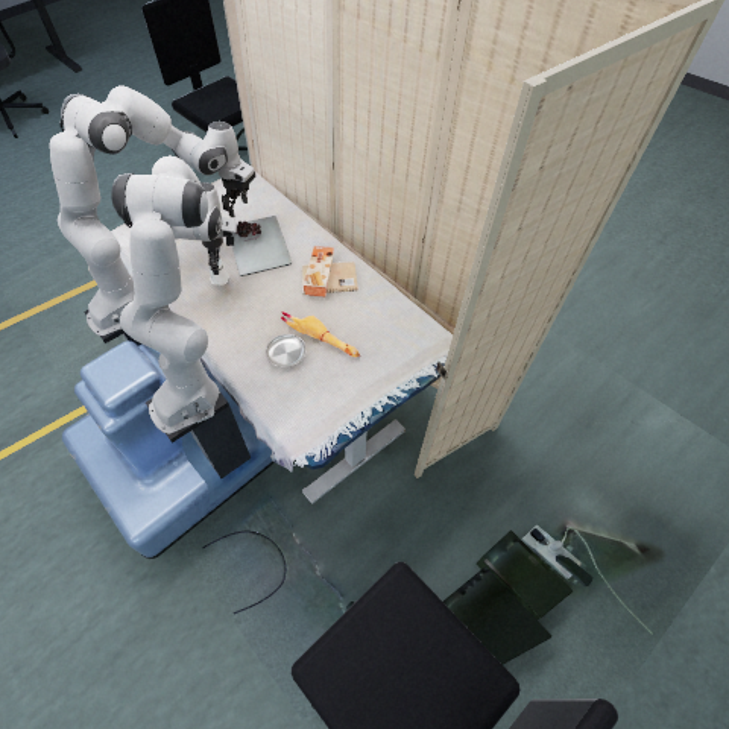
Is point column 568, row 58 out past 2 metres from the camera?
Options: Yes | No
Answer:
No
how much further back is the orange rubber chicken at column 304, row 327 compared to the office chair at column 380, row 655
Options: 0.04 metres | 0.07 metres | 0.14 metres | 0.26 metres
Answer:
0.26 metres
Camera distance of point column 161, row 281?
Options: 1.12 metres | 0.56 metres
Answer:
1.12 metres
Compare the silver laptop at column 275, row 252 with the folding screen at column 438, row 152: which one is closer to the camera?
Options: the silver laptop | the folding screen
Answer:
the folding screen
